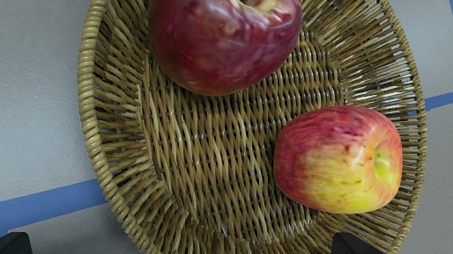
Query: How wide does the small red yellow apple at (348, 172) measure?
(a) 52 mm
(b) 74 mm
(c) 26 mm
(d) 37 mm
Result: b
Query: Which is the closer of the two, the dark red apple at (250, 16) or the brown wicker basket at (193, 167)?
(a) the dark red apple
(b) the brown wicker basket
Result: a
